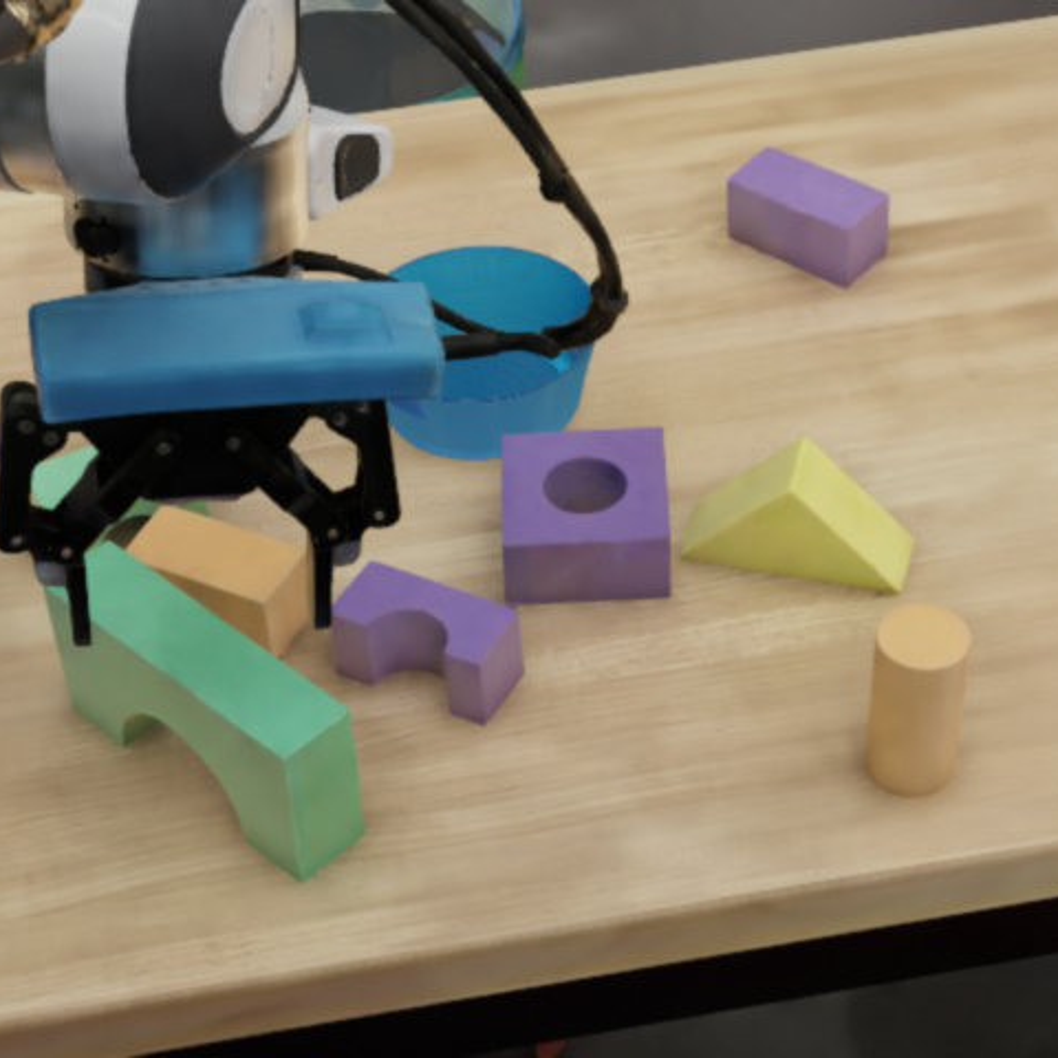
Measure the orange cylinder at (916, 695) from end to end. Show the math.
Physical span: about 8.5 cm
Edges: (905, 797), (927, 604)
Span in the image = sqrt((927 - 905)^2 + (797 - 604)^2) = 194 px
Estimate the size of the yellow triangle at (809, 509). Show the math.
Physical span: about 8.9 cm
Edges: (710, 493), (901, 525)
Span in the image = sqrt((901 - 710)^2 + (525 - 493)^2) = 194 px
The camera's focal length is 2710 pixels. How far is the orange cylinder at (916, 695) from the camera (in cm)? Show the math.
Depth = focal length * physical span / span in the image = 2710 * 8.5 / 194 = 118.7 cm
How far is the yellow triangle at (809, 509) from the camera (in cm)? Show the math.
Depth = focal length * physical span / span in the image = 2710 * 8.9 / 194 = 124.3 cm
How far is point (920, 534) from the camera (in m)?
1.25
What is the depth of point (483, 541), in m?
1.26
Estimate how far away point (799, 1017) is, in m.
2.27
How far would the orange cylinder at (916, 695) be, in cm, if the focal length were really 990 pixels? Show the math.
Depth = focal length * physical span / span in the image = 990 * 8.5 / 194 = 43.4 cm
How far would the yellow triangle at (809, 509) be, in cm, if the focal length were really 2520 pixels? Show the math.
Depth = focal length * physical span / span in the image = 2520 * 8.9 / 194 = 115.6 cm
